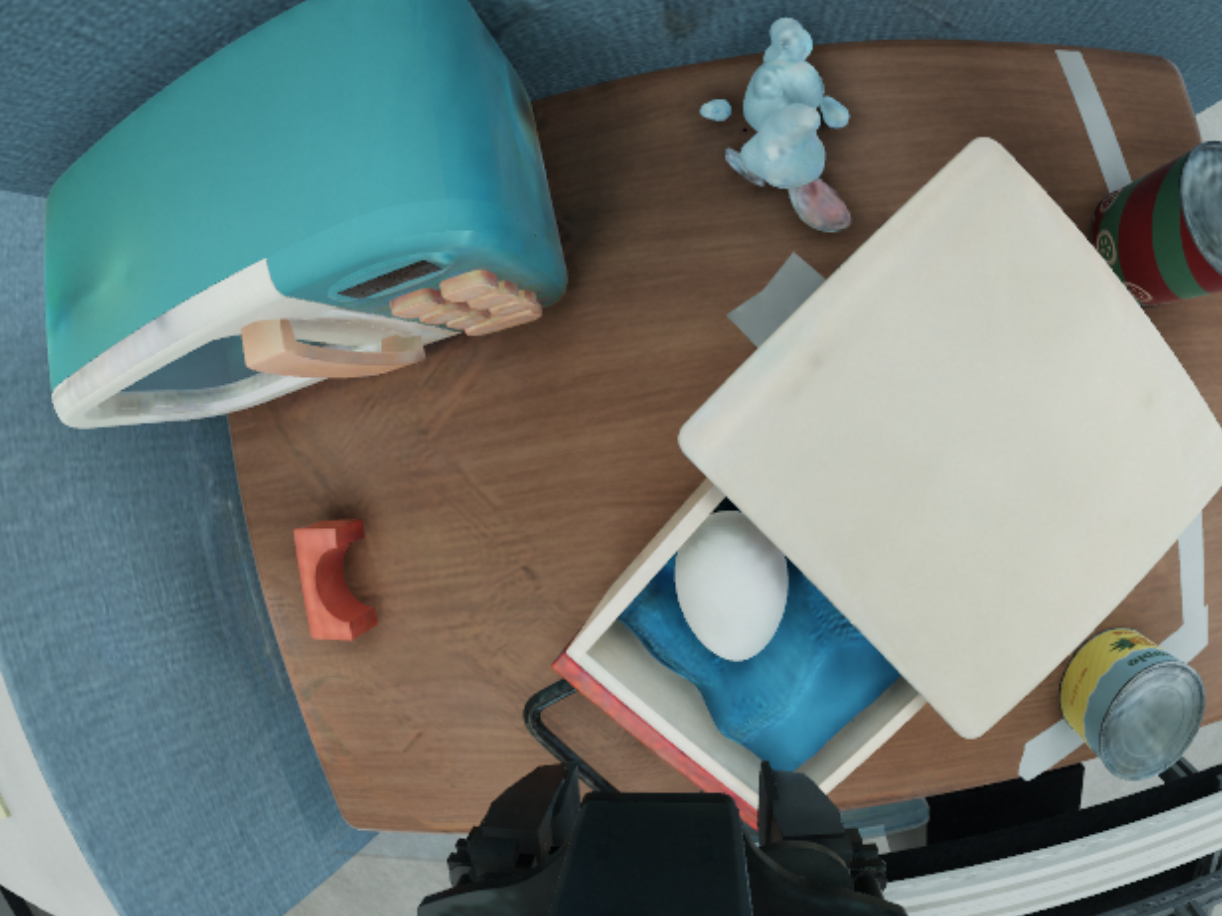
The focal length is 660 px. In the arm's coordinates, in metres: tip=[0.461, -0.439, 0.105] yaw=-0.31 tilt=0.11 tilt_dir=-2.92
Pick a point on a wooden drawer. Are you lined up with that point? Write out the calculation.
Wooden drawer: at (630, 676)
Where the gripper would land: (696, 671)
Error right in the picture ≈ -0.023 m
Error up in the picture ≈ 0.006 m
Picture right, in the arm's axes = (cos(yaw), sin(yaw)) = (cos(-0.31), sin(-0.31)) = (0.952, -0.305)
Picture up, in the arm's axes = (-sin(yaw), cos(yaw)) = (0.305, 0.952)
Move = error right × picture right + error up × picture up = -0.023 × (0.952, -0.305) + 0.006 × (0.305, 0.952) = (-0.020, 0.013) m
New position = tip + move = (0.461, -0.439) + (-0.020, 0.013) = (0.441, -0.426) m
Length of the move = √((-0.020)² + 0.013²) = 0.024 m
Lined up (within 0.02 m)? 0.024 ≥ 0.02, so no
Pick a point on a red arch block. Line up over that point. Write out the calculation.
Red arch block: at (326, 575)
Where the gripper would land: (696, 671)
Error right in the picture ≈ -0.201 m
Error up in the picture ≈ 0.023 m
Picture right, in the arm's axes = (cos(yaw), sin(yaw)) = (cos(-0.31), sin(-0.31)) = (0.952, -0.305)
Picture up, in the arm's axes = (-sin(yaw), cos(yaw)) = (0.305, 0.952)
Move = error right × picture right + error up × picture up = -0.201 × (0.952, -0.305) + 0.023 × (0.305, 0.952) = (-0.184, 0.083) m
New position = tip + move = (0.461, -0.439) + (-0.184, 0.083) = (0.277, -0.356) m
Length of the move = √((-0.184)² + 0.083²) = 0.202 m
Lined up already (within 0.02 m)? 0.202 ≥ 0.02, so no
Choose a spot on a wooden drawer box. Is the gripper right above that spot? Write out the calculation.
Wooden drawer box: at (994, 396)
Where the gripper would land: (696, 671)
Error right in the picture ≈ 0.097 m
Error up in the picture ≈ 0.113 m
Picture right, in the arm's axes = (cos(yaw), sin(yaw)) = (cos(-0.31), sin(-0.31)) = (0.952, -0.305)
Picture up, in the arm's axes = (-sin(yaw), cos(yaw)) = (0.305, 0.952)
Move = error right × picture right + error up × picture up = 0.097 × (0.952, -0.305) + 0.113 × (0.305, 0.952) = (0.127, 0.078) m
New position = tip + move = (0.461, -0.439) + (0.127, 0.078) = (0.588, -0.361) m
Length of the move = √(0.127² + 0.078²) = 0.149 m
Lined up (within 0.02 m)? 0.149 ≥ 0.02, so no
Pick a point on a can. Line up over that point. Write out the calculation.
Can: at (1151, 734)
Where the gripper would land: (696, 671)
Error right in the picture ≈ 0.222 m
Error up in the picture ≈ -0.037 m
Picture right, in the arm's axes = (cos(yaw), sin(yaw)) = (cos(-0.31), sin(-0.31)) = (0.952, -0.305)
Picture up, in the arm's axes = (-sin(yaw), cos(yaw)) = (0.305, 0.952)
Move = error right × picture right + error up × picture up = 0.222 × (0.952, -0.305) + (-0.037) × (0.305, 0.952) = (0.200, -0.103) m
New position = tip + move = (0.461, -0.439) + (0.200, -0.103) = (0.661, -0.542) m
Length of the move = √(0.200² + (-0.103)²) = 0.225 m
Lined up already (within 0.02 m)? 0.225 ≥ 0.02, so no
